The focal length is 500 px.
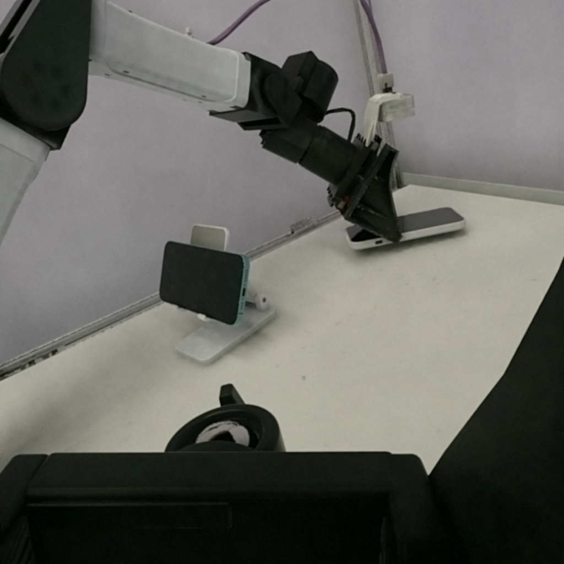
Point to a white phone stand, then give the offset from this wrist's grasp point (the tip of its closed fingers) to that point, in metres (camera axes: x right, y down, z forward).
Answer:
(211, 350), offset (-0.064, 0.028, 0.435)

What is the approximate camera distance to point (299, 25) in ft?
2.54

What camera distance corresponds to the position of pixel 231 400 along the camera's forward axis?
0.13m

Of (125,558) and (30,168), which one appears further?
(30,168)

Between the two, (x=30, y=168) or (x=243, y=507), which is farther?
(x=30, y=168)

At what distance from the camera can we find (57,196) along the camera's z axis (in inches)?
26.22

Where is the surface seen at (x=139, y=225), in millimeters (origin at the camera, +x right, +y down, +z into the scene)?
(-208, -82, 730)

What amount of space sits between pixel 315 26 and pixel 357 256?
0.39m

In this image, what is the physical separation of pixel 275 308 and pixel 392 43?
500mm

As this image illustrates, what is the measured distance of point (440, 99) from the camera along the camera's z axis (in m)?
0.77

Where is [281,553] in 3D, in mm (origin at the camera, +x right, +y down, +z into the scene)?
(0, 44, 81)

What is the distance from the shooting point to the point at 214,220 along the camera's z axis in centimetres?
78.6

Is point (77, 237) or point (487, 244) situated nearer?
point (487, 244)

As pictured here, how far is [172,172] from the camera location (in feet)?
2.41

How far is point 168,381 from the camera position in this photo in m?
0.52

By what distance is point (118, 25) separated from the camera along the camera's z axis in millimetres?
422

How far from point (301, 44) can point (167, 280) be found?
45.3 cm

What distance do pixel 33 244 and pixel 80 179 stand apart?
0.10m
